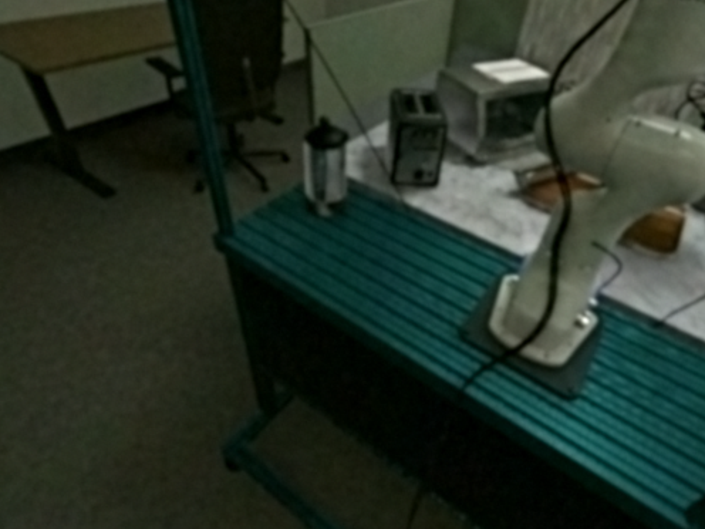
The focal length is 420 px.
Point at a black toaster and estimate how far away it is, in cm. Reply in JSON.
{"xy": [420, 132], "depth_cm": 102.7}
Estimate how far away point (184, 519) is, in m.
1.25
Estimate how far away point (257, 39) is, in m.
2.06
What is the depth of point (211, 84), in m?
2.04
